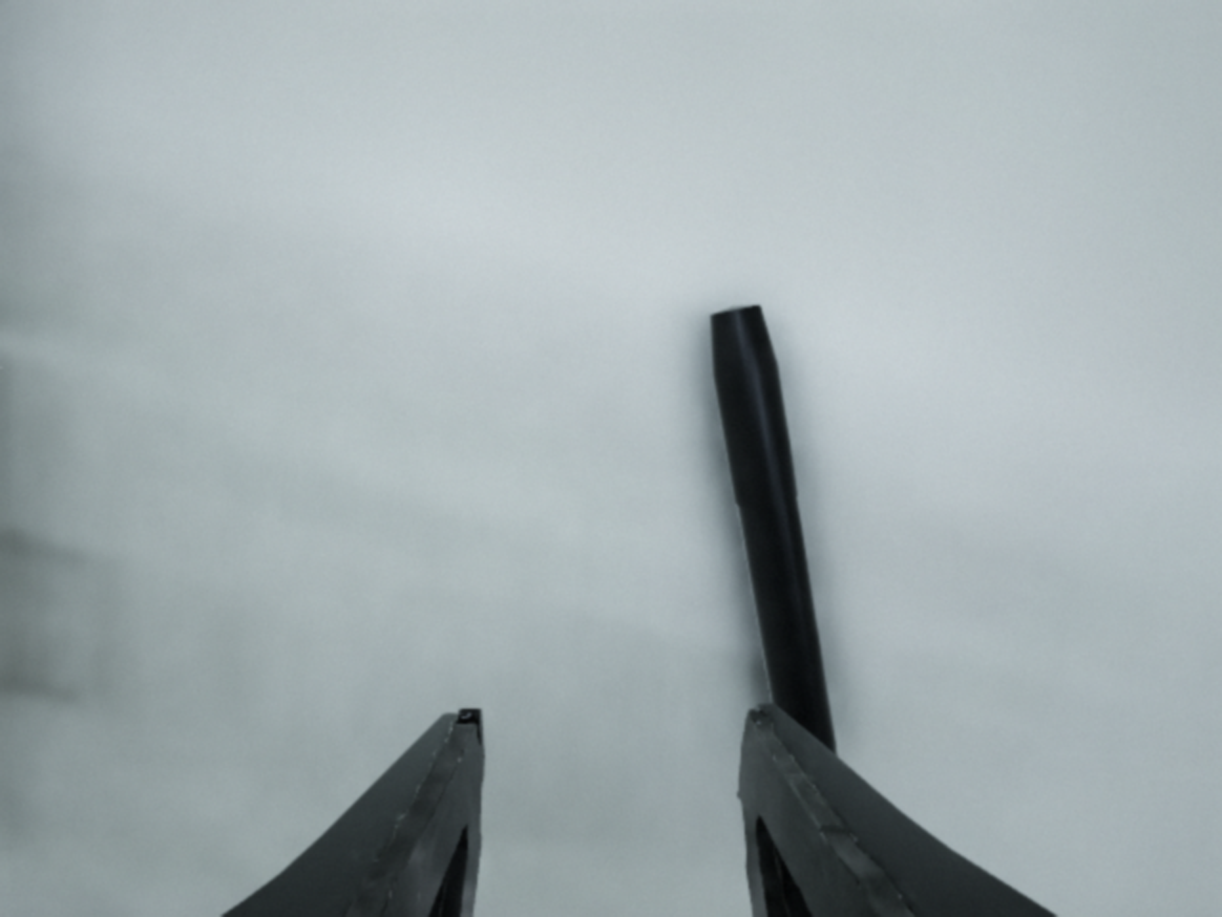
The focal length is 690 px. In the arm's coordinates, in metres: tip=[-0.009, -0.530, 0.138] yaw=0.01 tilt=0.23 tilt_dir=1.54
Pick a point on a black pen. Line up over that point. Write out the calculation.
Black pen: at (783, 558)
Going straight down, the gripper lands at: (602, 583)
Offset right in the picture ≈ 0.038 m
Offset up in the picture ≈ 0.011 m
Picture right, in the arm's axes = (cos(yaw), sin(yaw)) = (cos(0.01), sin(0.01)) = (1.000, 0.010)
Picture up, in the arm's axes = (-sin(yaw), cos(yaw)) = (-0.010, 1.000)
Move = offset right * picture right + offset up * picture up = 0.038 * (1.000, 0.010) + 0.011 * (-0.010, 1.000) = (0.038, 0.011) m
New position = tip + move = (-0.009, -0.530) + (0.038, 0.011) = (0.029, -0.519) m
Distance to move = sqrt(0.038^2 + 0.011^2) = 0.040 m
Already lined up (within 0.02 m)? 0.040 >= 0.02, so no
